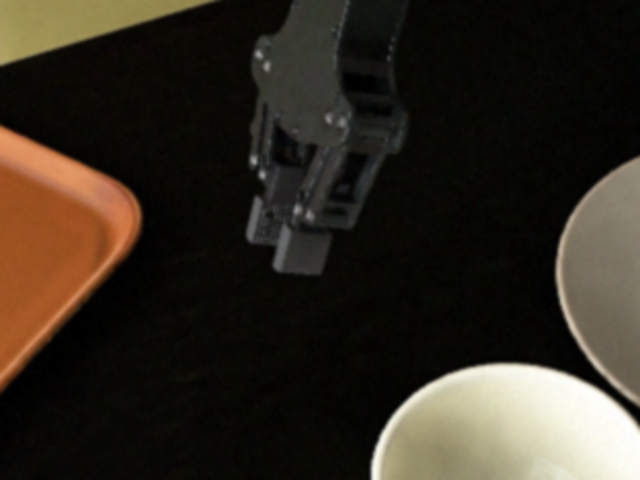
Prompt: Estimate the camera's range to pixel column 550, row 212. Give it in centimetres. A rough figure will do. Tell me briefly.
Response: Estimated at 72 cm.

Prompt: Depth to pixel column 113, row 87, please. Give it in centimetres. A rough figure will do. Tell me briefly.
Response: Around 79 cm.

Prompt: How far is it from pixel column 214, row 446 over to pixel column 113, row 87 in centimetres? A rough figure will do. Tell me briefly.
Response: Roughly 23 cm in a straight line.

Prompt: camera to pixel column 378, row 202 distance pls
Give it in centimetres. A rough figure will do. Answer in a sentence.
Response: I'd estimate 73 cm.

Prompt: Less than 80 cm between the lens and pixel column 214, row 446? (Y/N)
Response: Y.

